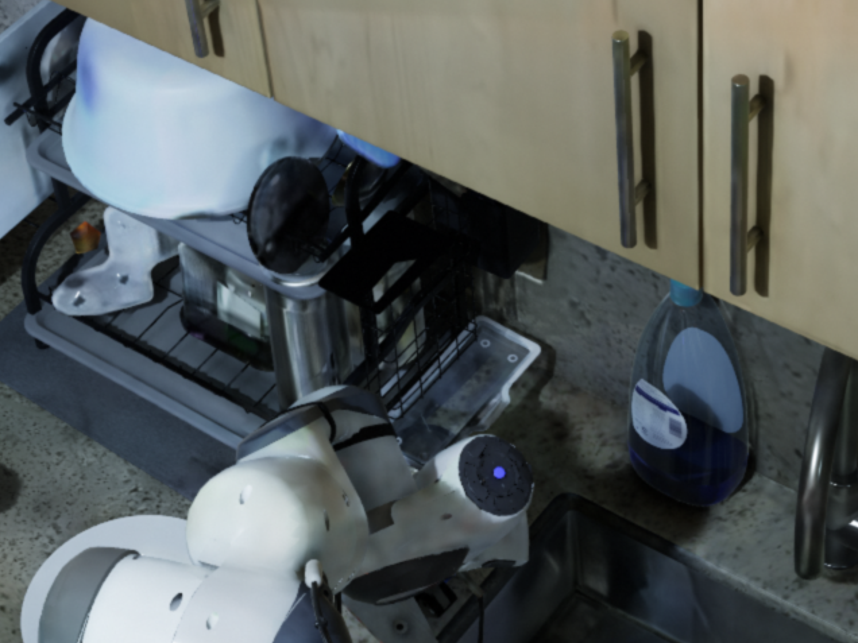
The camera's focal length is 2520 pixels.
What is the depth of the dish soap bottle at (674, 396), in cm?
237.1
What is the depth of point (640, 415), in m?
2.398
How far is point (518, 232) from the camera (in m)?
2.372
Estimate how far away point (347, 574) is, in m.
1.817
